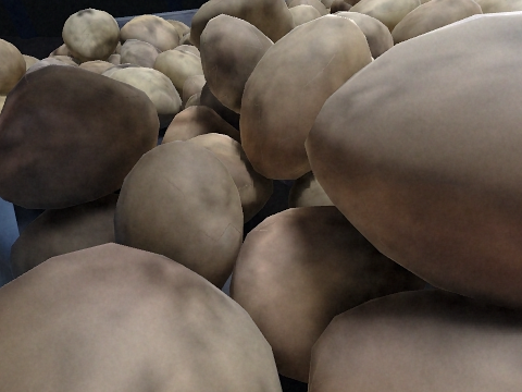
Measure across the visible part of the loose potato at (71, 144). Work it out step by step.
True size ≈ 4.2 cm
Endpoints: (48, 208), (97, 73)
Size in pixels = √((97 − 48)² + (208 − 73)²) = 144 px
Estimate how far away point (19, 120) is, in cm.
6.7
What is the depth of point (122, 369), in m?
0.033
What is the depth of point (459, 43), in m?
0.041
